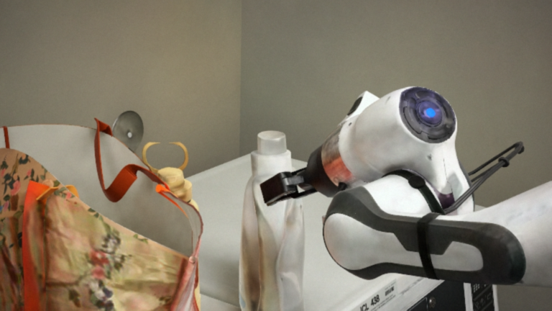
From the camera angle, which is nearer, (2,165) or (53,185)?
(53,185)

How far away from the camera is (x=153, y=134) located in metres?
2.157

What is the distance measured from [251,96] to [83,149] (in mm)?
1122

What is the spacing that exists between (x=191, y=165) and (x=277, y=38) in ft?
1.346

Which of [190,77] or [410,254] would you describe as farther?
[190,77]

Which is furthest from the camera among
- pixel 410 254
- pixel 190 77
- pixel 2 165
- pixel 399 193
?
pixel 190 77

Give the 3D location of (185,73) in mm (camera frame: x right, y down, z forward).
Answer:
(-231, -211, 2219)

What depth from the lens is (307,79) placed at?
7.534ft

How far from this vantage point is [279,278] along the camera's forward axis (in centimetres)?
130.6

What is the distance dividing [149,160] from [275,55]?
457 millimetres

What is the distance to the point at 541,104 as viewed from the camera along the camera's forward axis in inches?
76.58

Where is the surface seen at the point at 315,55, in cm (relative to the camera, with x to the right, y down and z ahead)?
(10.4, -26.2, 226.3)

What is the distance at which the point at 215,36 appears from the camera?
229.6 centimetres

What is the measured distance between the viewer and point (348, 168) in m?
1.024

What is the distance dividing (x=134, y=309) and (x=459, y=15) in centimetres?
129.7

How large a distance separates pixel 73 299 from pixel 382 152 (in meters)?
0.376

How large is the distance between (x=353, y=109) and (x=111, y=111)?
1.038 metres

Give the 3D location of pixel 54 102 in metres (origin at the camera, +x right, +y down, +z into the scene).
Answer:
(-0.476, -0.114, 1.865)

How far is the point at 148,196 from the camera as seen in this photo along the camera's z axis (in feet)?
4.188

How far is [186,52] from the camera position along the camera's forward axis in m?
2.205

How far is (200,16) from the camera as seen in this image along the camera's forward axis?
222.7cm

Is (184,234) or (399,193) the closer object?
(399,193)

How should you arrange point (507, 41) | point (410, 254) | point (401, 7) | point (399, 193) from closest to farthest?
1. point (410, 254)
2. point (399, 193)
3. point (507, 41)
4. point (401, 7)
